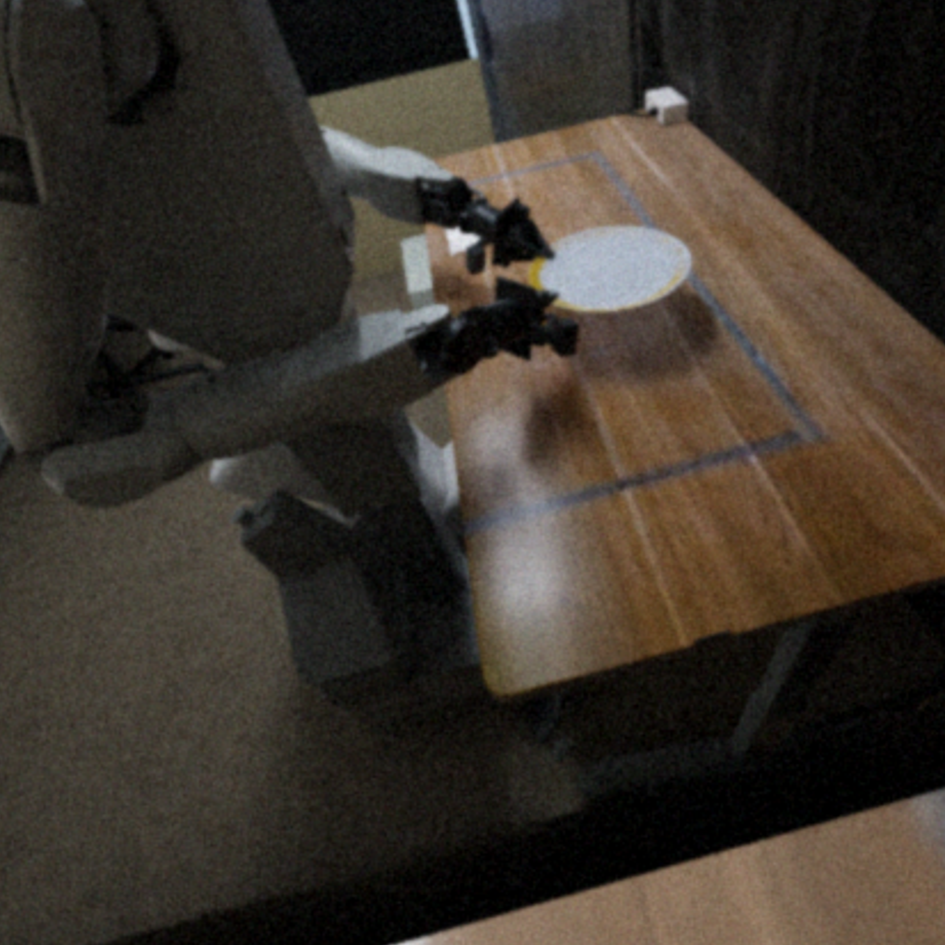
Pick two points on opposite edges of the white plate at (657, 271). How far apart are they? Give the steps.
True span ~ 26.1 cm
Opposite edges: (529, 270), (690, 270)
Apparent span = 690 - 529 = 161 px
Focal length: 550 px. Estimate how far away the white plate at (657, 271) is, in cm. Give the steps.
Distance = focal length * true span / apparent span = 550 * 26.1 / 161 = 89.2 cm
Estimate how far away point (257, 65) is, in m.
0.529
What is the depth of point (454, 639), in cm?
129.6
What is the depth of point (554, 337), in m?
0.711
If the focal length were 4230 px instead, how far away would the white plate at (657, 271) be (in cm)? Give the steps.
Distance = focal length * true span / apparent span = 4230 * 26.1 / 161 = 685.7 cm
